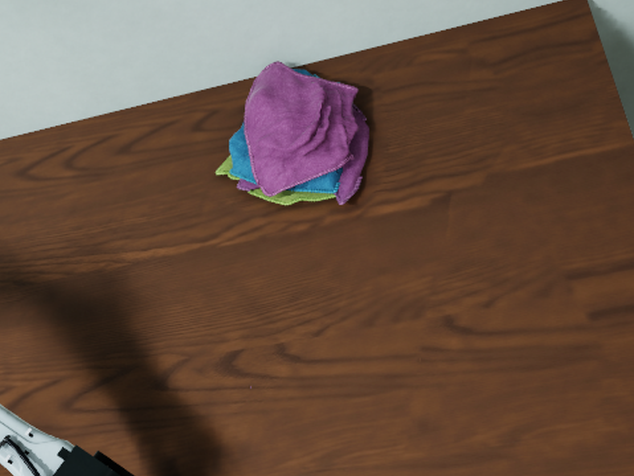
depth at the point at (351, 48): 1368 mm
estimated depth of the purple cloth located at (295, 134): 1207 mm
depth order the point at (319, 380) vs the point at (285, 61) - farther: the point at (285, 61)
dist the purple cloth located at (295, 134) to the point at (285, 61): 234 mm
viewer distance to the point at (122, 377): 1132 mm
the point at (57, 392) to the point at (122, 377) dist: 101 mm
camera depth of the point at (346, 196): 1173 mm
